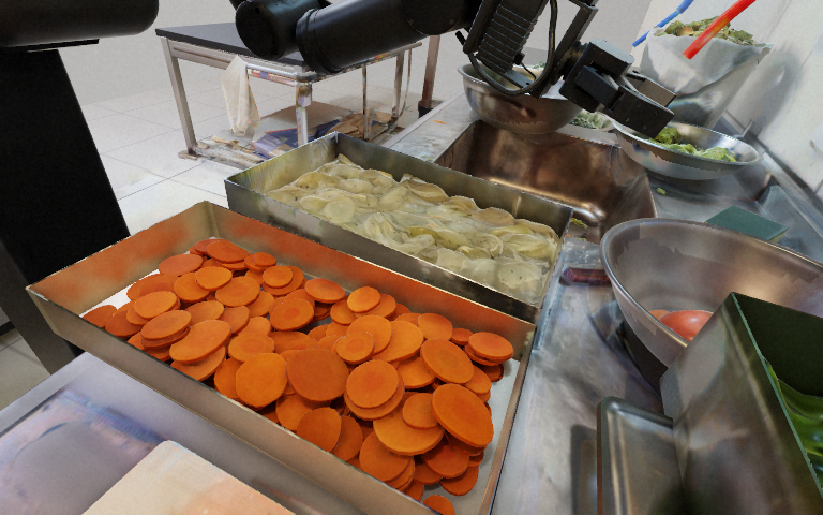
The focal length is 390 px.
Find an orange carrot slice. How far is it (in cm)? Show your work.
Location: (371, 388)
Edges: (346, 385), (398, 385)
Span in pixels = 398 - 346 = 52 px
Actual span ≈ 3.7 cm
Distance from the camera = focal length * actual span / span in pixels = 390 * 3.7 / 52 = 27.8 cm
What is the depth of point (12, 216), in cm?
48.5
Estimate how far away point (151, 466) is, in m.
0.238
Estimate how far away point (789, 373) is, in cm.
22.6
